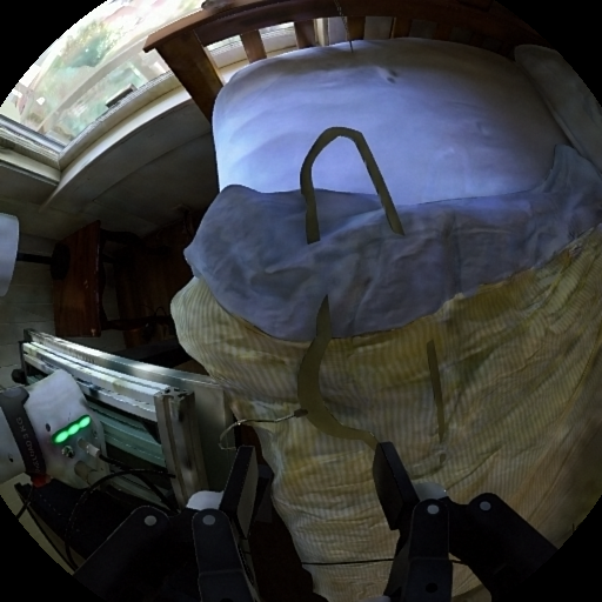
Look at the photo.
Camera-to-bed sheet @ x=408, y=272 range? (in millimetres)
185 mm
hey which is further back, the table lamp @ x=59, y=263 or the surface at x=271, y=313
the table lamp @ x=59, y=263
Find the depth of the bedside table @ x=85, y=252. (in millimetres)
642 mm
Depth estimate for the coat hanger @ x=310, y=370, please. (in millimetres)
202 mm
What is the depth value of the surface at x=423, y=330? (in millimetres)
203 mm
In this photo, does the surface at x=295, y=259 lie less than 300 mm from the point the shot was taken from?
yes
